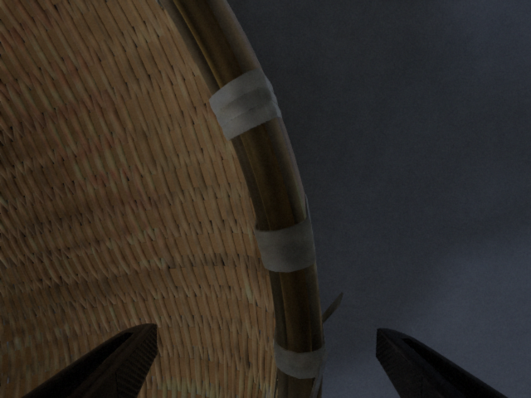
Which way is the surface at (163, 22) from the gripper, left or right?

Left

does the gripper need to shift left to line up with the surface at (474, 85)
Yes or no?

No

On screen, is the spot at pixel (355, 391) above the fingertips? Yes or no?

No

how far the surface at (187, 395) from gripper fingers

93 mm

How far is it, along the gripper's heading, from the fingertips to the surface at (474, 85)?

25 mm

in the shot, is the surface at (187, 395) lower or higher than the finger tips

Lower

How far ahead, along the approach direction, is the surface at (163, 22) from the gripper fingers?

15 mm

